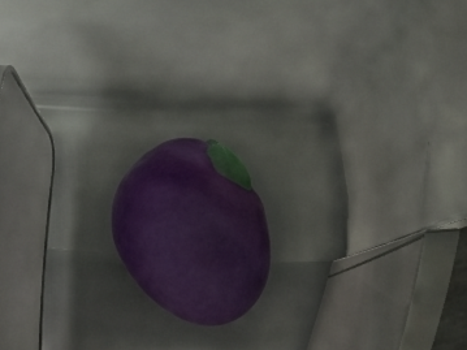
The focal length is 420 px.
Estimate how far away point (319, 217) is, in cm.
20.9
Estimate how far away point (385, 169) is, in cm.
17.0
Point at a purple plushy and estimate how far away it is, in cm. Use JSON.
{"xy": [202, 193], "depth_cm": 14.7}
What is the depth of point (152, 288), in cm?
14.6
